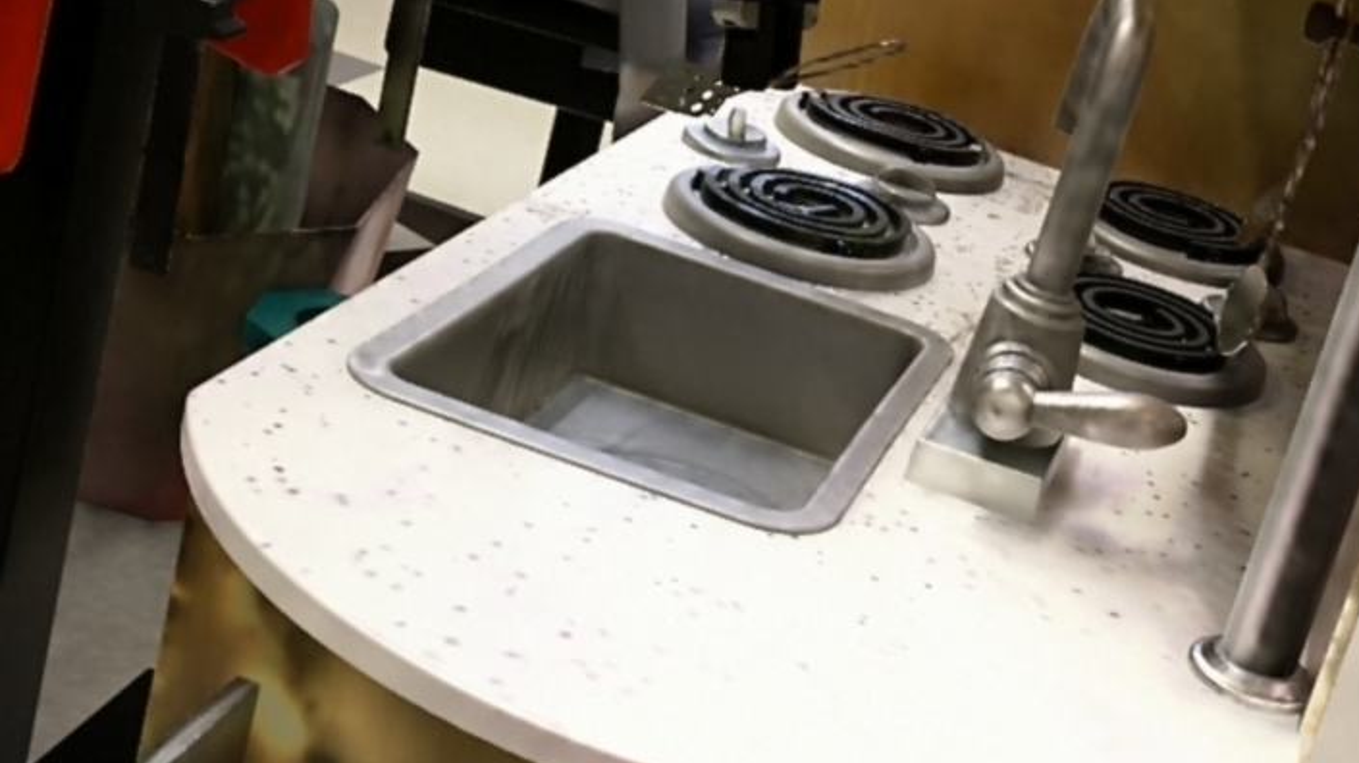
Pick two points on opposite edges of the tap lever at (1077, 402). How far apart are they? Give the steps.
Real size ≈ 7.6 cm
Opposite edges: (973, 393), (1179, 411)
Size in pixels = √((1179 - 973)² + (411 - 393)²) = 207 px
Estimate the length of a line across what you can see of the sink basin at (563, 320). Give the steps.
Real size ≈ 18.6 cm
Opposite edges: (449, 291), (892, 445)
Size in pixels = √((892 - 449)² + (445 - 291)²) = 469 px
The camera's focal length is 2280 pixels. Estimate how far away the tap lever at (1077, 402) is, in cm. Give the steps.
Distance = focal length · real size / size in pixels = 2280 · 7.6 / 207 = 83.7 cm
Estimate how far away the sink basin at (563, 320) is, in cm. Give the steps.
Distance = focal length · real size / size in pixels = 2280 · 18.6 / 469 = 90.4 cm
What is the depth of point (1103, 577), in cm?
82.6
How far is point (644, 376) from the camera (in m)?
1.031
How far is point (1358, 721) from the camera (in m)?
2.087
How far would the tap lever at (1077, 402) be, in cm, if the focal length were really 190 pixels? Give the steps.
Distance = focal length · real size / size in pixels = 190 · 7.6 / 207 = 7.0 cm
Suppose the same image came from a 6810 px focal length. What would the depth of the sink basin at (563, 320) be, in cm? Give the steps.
Distance = focal length · real size / size in pixels = 6810 · 18.6 / 469 = 270.1 cm
